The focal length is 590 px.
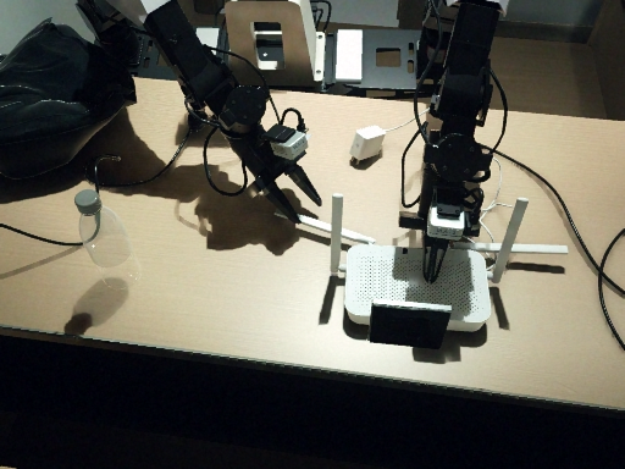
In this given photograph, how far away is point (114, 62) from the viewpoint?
1.05 metres

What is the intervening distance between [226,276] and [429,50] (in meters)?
0.63

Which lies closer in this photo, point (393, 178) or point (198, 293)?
point (198, 293)

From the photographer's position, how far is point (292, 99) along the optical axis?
1120 mm

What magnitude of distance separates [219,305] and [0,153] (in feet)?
1.41

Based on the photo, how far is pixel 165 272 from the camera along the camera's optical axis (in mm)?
887

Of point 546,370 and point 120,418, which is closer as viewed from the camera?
point 546,370

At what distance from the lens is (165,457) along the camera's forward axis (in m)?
1.46

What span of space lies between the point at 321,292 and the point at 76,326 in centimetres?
35.1

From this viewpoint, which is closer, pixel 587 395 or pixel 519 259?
pixel 587 395

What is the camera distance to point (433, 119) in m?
1.08

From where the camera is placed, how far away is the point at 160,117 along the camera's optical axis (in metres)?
1.09

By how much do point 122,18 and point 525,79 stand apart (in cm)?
165.9

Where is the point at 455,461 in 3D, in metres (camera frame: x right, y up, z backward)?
(0.246, -0.388, -1.013)

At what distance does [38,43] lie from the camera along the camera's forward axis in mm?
1047

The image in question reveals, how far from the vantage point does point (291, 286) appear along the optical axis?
87.1cm

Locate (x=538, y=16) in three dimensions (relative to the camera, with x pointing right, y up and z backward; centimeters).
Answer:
(91.5, 88.1, -239.0)

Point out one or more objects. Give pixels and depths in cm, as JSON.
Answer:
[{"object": "white adapter", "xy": [363, 139], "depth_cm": 97.6}, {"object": "black power cable", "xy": [195, 123], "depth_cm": 105.5}, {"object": "black bag", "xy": [71, 98], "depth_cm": 98.0}, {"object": "clear water bottle", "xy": [114, 235], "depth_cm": 77.6}, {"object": "white router", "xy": [464, 272], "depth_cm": 83.7}]
